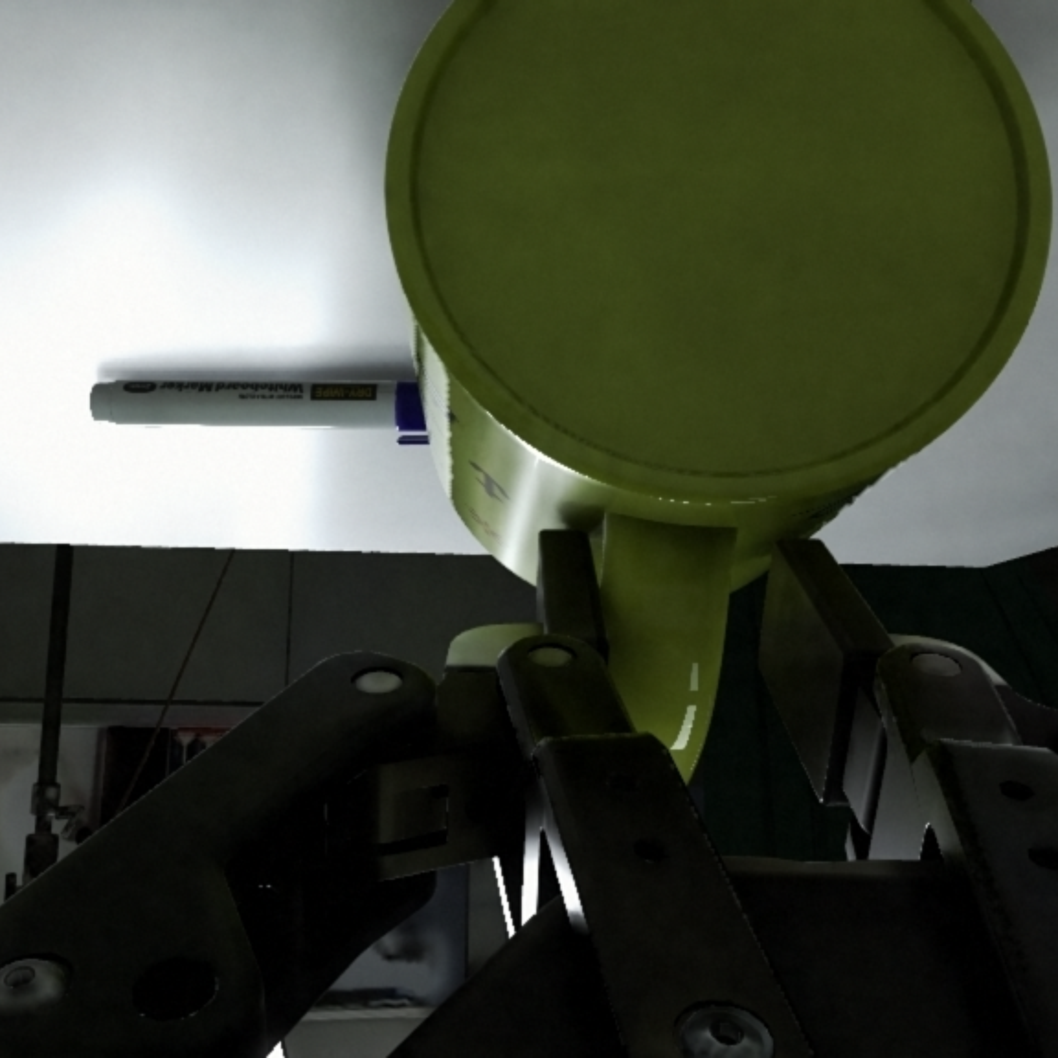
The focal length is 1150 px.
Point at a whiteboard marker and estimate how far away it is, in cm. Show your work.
Position in the image: (357, 401)
Endpoints: (90, 405), (394, 405)
Size in pixels = 394 − 90 = 304 px
Actual size ≈ 9.3 cm
Depth = focal length × actual size / size in pixels = 1150 × 9.3 / 304 = 35.2 cm
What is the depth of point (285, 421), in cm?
34.9
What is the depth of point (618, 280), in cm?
14.1
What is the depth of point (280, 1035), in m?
0.106
